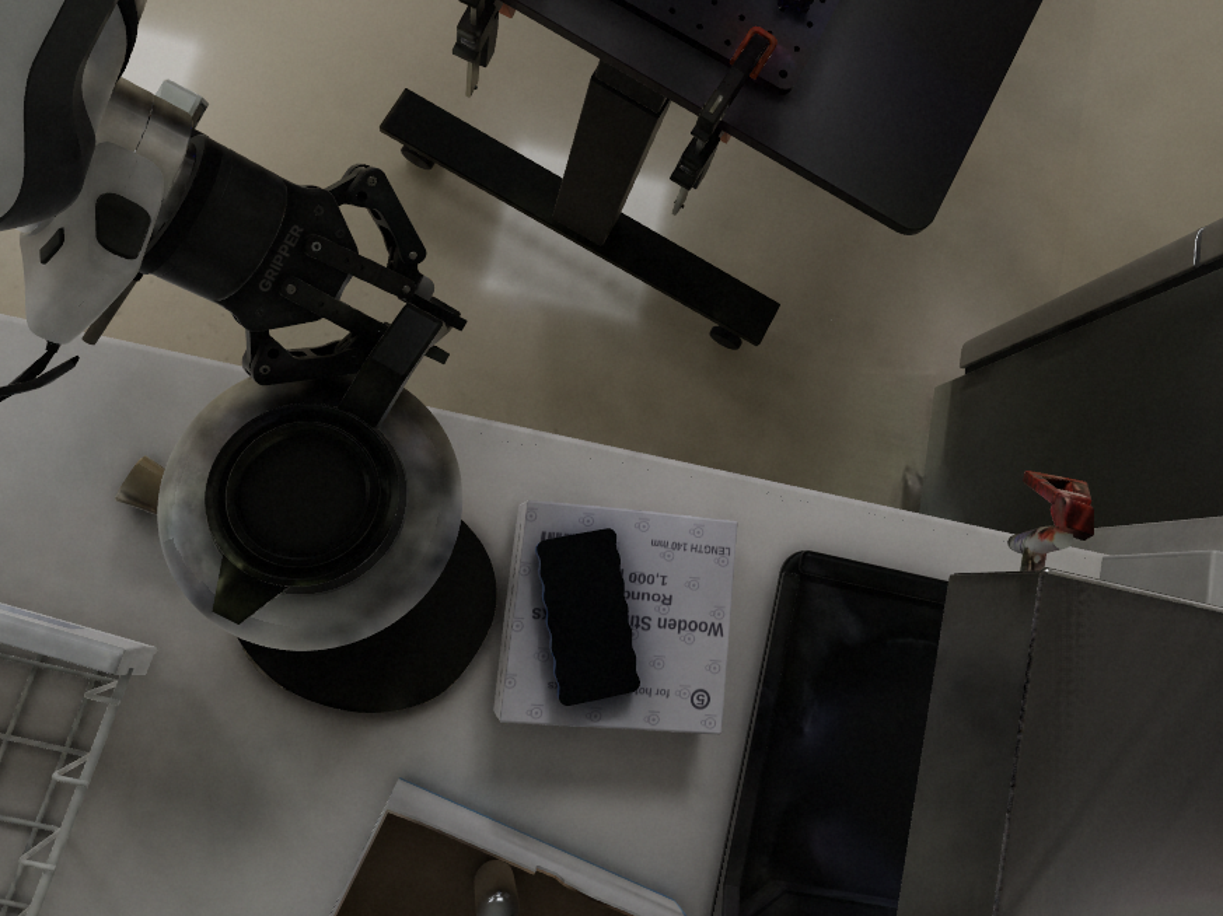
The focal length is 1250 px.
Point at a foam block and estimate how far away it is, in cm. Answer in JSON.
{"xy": [575, 609], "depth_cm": 80.2}
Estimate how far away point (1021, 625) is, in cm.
51.9
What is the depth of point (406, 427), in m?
0.70
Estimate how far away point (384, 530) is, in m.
0.64
